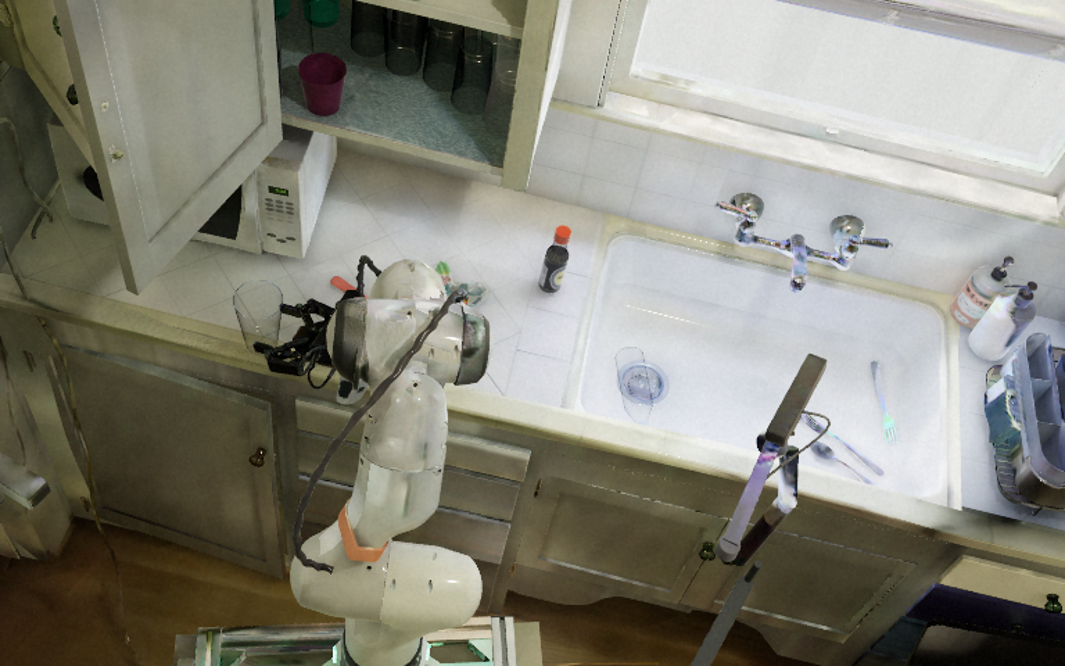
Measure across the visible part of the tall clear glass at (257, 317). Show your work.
Actual span ~ 7.5 cm
Edges: (237, 317), (281, 317)
Span in pixels = 281 - 237 = 44 px
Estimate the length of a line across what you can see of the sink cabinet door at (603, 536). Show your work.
Actual span ~ 37.4 cm
Edges: (527, 517), (702, 561)
Span in pixels = sqrt((702 - 527)**2 + (561 - 517)**2) = 180 px
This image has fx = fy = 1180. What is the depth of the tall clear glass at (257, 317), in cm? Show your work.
Depth = focal length * actual span / span in pixels = 1180 * 7.5 / 44 = 201.1 cm
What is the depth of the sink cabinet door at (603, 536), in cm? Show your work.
Depth = focal length * actual span / span in pixels = 1180 * 37.4 / 180 = 245.2 cm
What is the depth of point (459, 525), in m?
2.494
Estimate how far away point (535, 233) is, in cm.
240.8
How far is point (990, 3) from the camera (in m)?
1.916
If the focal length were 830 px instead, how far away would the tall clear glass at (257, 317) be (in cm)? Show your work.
Depth = focal length * actual span / span in pixels = 830 * 7.5 / 44 = 141.5 cm
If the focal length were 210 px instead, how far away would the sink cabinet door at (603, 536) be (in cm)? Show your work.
Depth = focal length * actual span / span in pixels = 210 * 37.4 / 180 = 43.6 cm
